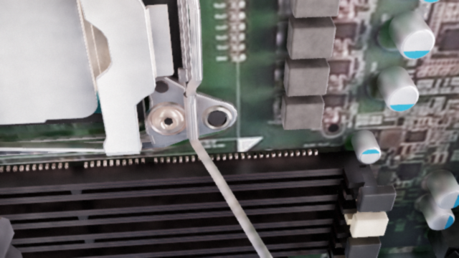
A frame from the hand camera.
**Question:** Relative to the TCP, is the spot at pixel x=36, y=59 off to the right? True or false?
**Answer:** False

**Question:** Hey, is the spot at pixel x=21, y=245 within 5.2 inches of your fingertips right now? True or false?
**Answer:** True

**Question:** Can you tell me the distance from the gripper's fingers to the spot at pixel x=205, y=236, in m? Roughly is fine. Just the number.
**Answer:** 0.07

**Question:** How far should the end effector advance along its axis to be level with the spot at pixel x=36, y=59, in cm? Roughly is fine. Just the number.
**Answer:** 4

